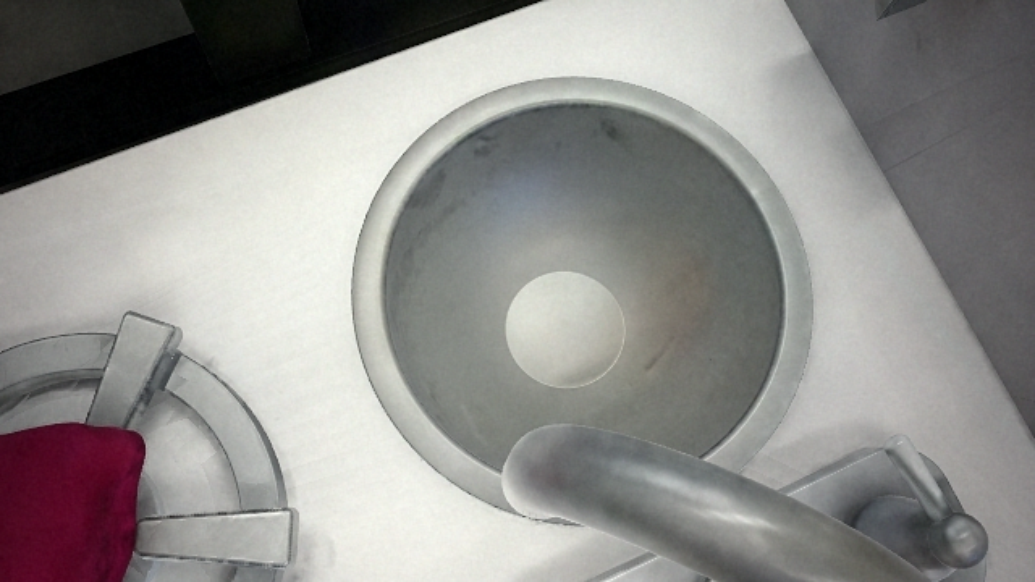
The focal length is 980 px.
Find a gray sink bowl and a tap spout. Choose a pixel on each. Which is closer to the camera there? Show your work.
Gray sink bowl: at (573, 267), depth ≈ 41.5 cm
Tap spout: at (759, 521), depth ≈ 16.7 cm
Compare the depths: 16.7 < 41.5
Closer: tap spout
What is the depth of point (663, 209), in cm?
39.8
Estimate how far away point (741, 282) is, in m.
0.378
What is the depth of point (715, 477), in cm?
17.3
